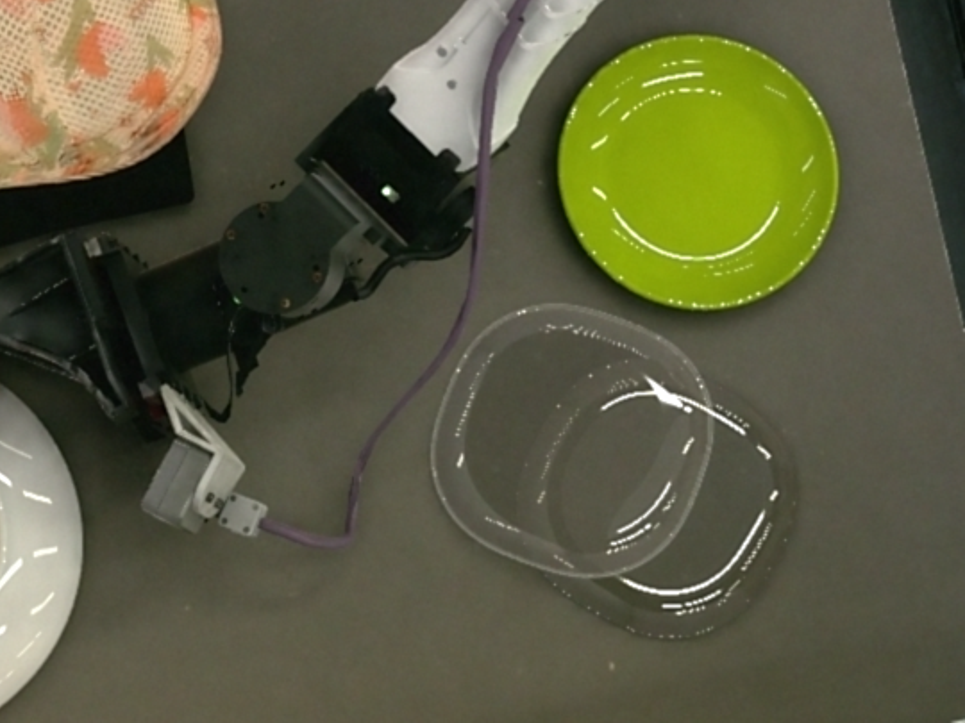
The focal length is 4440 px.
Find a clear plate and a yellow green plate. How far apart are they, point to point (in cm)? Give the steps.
Clear plate: at (681, 582), depth ≈ 234.6 cm
Yellow green plate: at (699, 122), depth ≈ 241.9 cm
Offset in the image plane ≈ 24.6 cm
Depth offset = 241.9 - 234.6 = 7.3 cm
Distance = sqrt(offset in the image plane^2 + depth offset^2) = sqrt(24.6^2 + 7.3^2) = 25.7 cm
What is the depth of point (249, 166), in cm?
240.1
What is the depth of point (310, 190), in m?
2.21
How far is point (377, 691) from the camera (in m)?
2.34
